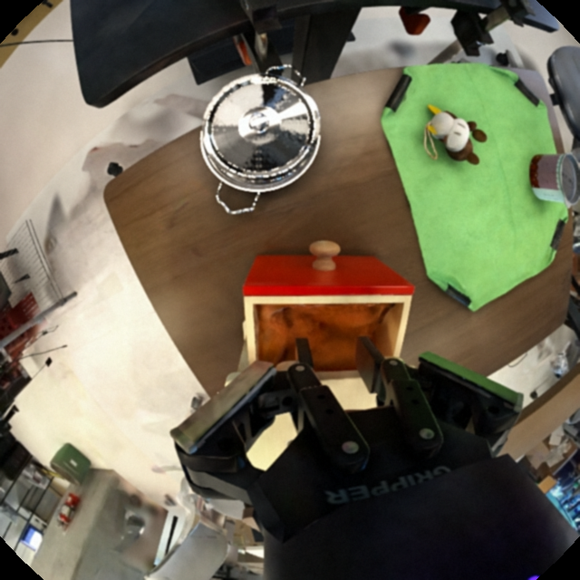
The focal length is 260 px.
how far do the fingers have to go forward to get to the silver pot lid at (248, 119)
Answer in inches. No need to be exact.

Approximately 2 in.

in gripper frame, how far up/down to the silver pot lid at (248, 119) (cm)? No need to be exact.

Shift 17 cm up.

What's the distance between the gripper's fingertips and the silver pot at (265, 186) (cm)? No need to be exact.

It measures 14 cm.

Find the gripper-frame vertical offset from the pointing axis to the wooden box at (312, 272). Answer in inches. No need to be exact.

Move 2 in up.

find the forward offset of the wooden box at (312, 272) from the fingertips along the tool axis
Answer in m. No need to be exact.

Estimated 0.03 m.

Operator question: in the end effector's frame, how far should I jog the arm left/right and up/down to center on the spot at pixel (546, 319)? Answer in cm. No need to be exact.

To line the gripper up with the spot at pixel (546, 319) in its own frame, it should move 42 cm to the right and 4 cm down.

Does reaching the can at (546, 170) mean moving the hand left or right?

Confirmed: right.

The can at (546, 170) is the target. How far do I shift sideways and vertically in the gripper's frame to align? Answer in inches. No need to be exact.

Shift 11 in to the right and 7 in up.

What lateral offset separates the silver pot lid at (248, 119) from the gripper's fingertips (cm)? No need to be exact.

Probably 6 cm to the left.

